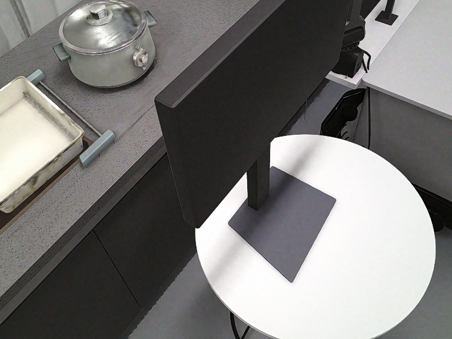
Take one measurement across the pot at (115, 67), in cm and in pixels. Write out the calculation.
Actual size ≈ 23.6 cm
Edges: (69, 65), (153, 42)
Size in pixels = √((153 - 69)² + (65 - 42)²) = 87 px
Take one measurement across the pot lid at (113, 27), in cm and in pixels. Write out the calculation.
Actual size ≈ 23.1 cm
Edges: (59, 27), (144, 27)
Size in pixels = 144 - 59 = 85 px
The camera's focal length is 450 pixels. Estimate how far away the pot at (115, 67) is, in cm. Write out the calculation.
Depth = focal length × actual size / size in pixels = 450 × 23.6 / 87 = 122.1 cm
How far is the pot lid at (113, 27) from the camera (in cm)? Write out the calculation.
Depth = focal length × actual size / size in pixels = 450 × 23.1 / 85 = 122.3 cm
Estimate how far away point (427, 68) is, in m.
1.40
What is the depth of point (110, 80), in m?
1.23
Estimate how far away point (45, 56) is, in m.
1.36
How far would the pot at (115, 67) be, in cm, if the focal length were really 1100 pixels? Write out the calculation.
Depth = focal length × actual size / size in pixels = 1100 × 23.6 / 87 = 298.4 cm
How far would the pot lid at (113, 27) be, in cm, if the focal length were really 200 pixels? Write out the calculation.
Depth = focal length × actual size / size in pixels = 200 × 23.1 / 85 = 54.4 cm
